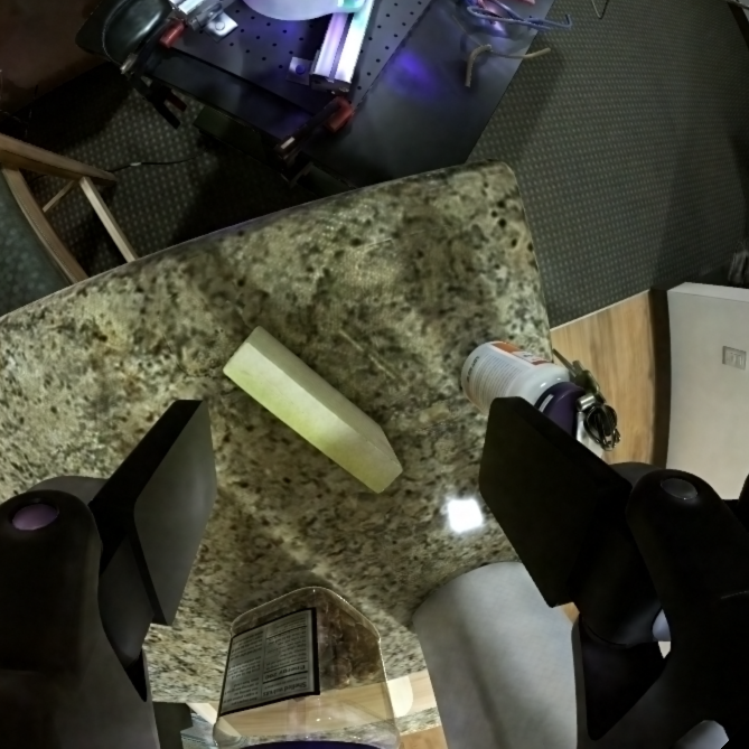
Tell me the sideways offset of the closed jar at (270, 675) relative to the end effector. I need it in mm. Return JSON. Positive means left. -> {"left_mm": 39}
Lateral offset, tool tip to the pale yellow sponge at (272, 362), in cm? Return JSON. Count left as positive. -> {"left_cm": 2.9}
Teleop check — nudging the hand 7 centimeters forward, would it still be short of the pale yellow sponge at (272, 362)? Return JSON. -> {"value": true}
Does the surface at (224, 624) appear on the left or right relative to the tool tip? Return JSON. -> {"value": "left"}
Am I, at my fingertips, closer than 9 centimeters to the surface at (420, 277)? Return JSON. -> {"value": false}
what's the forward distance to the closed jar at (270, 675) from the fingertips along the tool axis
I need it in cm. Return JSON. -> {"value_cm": 9.4}
